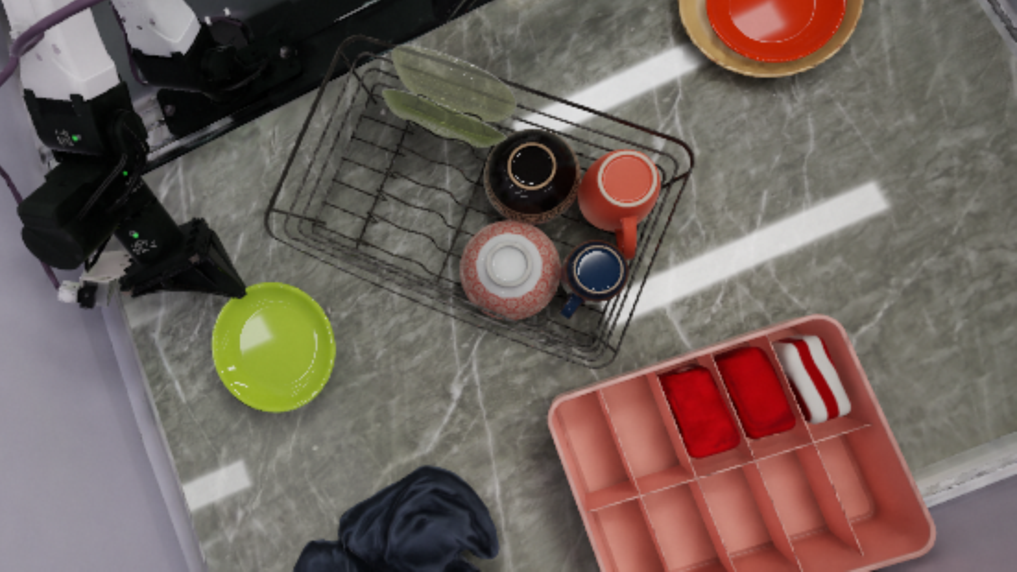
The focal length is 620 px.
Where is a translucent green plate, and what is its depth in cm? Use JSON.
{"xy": [445, 83], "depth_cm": 64.0}
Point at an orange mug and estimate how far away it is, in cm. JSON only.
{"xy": [628, 183], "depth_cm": 61.5}
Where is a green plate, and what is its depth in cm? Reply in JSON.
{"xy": [275, 323], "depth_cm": 72.9}
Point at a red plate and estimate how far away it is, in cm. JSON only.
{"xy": [765, 10], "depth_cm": 73.4}
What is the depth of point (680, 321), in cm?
71.1
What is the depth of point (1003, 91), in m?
0.69
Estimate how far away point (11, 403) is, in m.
0.66
